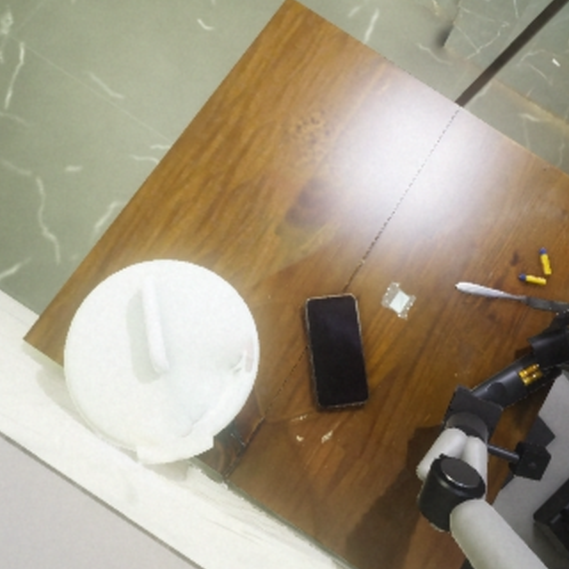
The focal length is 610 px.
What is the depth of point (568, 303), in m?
1.016
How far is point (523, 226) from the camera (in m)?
1.040
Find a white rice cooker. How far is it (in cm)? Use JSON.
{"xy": [198, 367], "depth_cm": 69.9}
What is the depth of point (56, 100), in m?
1.795
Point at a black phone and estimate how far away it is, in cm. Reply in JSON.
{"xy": [342, 336], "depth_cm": 94.9}
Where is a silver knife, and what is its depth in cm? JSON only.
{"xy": [543, 304], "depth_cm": 100.8}
